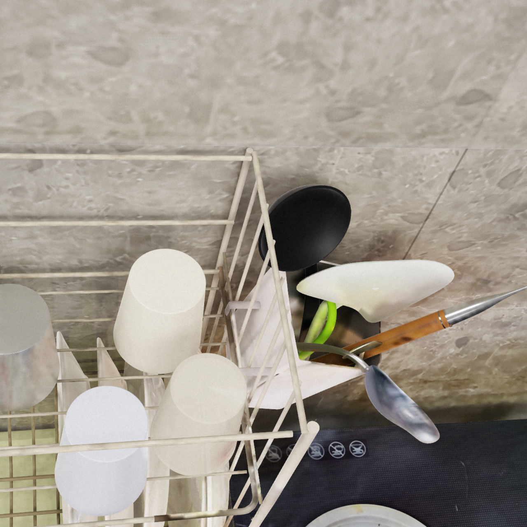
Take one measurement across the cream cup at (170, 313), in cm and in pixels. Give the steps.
Actual size ~ 6.4 cm
Edge pixels: (121, 300), (202, 322)
Size in the image = sqrt((202 - 121)**2 + (322 - 300)**2) = 84 px
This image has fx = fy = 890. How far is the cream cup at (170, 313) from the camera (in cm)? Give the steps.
Depth = focal length * actual size / size in the image = 890 * 6.4 / 84 = 67.8 cm
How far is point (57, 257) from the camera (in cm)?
74.4
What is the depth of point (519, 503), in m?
1.021
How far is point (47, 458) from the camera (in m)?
1.011
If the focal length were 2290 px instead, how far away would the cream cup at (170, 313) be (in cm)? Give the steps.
Depth = focal length * actual size / size in the image = 2290 * 6.4 / 84 = 174.5 cm
